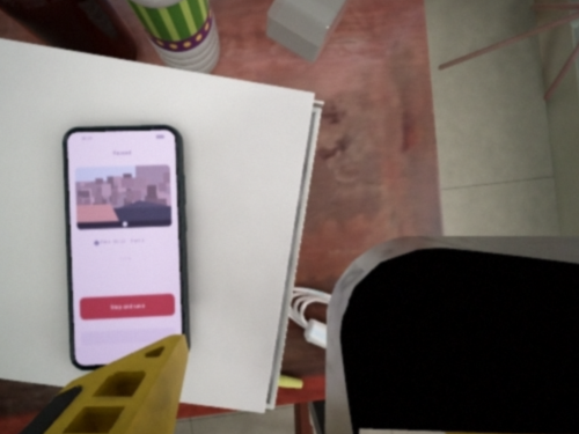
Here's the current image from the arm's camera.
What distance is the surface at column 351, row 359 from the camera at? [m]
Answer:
0.02 metres
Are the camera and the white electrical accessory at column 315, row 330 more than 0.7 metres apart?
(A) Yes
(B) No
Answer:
B
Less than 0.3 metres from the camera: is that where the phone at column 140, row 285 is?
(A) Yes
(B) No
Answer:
A
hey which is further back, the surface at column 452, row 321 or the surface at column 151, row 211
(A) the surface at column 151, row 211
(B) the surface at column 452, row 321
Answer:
A
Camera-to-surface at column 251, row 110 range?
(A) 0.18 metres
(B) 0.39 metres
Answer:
A
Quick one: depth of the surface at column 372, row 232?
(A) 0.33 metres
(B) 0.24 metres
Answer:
A
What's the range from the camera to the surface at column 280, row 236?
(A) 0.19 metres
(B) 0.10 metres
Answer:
A
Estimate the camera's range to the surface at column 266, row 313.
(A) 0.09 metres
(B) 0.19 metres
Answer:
B
